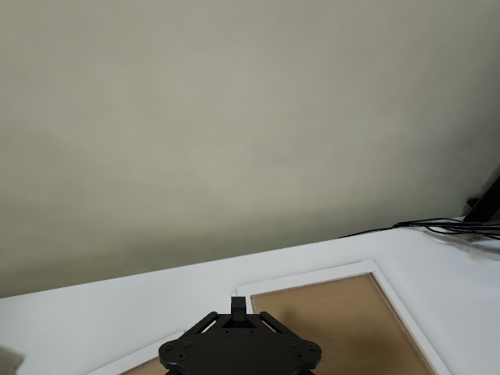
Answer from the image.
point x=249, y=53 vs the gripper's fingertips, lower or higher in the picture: higher
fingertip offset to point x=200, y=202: left by 2.5 in, up by 2.7 in and forward by 8.0 in
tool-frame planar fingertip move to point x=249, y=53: right by 0.5 in and up by 9.8 in
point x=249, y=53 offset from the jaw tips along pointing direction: 2.9 in
